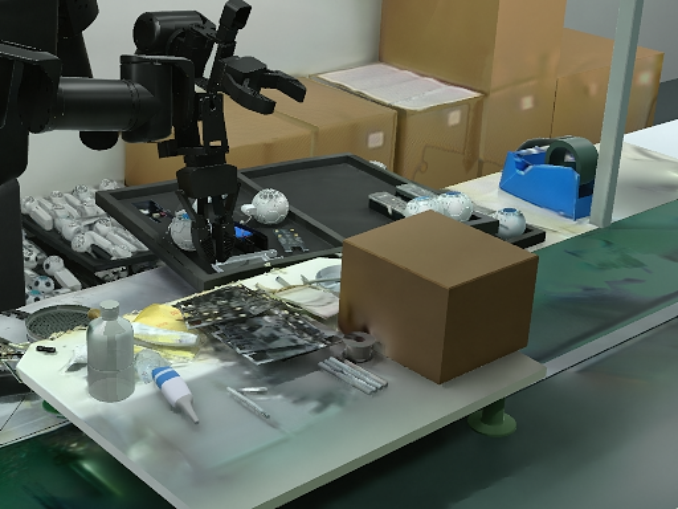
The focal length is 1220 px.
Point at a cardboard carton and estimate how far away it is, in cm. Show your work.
Pixel: (433, 318)
Endpoints: (341, 257), (528, 337)
Size in pixels = √((528 − 341)² + (337 − 257)²) = 203 px
Physical size ≈ 28.1 cm
Depth = focal length × physical size ÷ size in pixels = 1220 × 28.1 ÷ 203 = 168.9 cm
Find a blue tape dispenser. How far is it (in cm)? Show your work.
Pixel: (543, 176)
Endpoints: (542, 207), (560, 140)
Size in pixels = √((560 − 542)² + (207 − 140)²) = 69 px
Physical size ≈ 14.3 cm
Depth = focal length × physical size ÷ size in pixels = 1220 × 14.3 ÷ 69 = 252.8 cm
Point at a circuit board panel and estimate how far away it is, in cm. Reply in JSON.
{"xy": [260, 332], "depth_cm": 163.5}
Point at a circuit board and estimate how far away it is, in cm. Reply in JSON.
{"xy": [291, 237], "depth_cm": 204.9}
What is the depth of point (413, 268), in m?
1.58
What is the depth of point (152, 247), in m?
1.99
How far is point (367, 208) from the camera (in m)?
2.21
